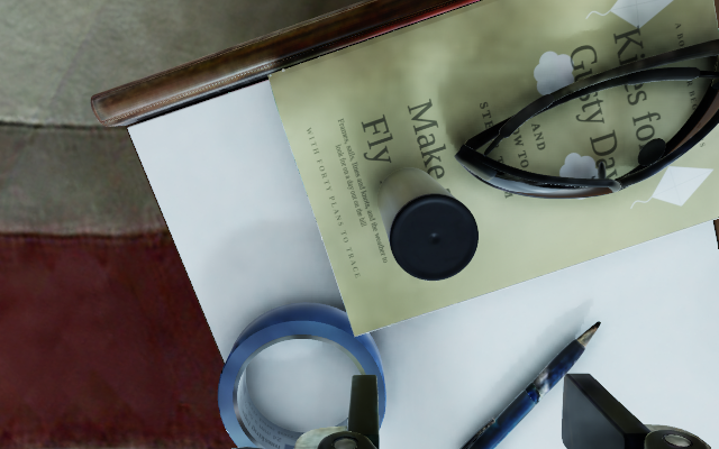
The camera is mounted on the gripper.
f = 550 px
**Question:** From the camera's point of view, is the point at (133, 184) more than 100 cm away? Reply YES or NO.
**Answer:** NO

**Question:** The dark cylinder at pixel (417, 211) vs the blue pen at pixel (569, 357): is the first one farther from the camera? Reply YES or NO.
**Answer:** NO

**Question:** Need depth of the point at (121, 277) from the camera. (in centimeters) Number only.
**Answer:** 73.3

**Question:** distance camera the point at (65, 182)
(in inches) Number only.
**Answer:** 27.8

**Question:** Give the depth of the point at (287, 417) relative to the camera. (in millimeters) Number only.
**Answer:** 336

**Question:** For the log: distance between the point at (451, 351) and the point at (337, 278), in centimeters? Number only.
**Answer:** 9.3

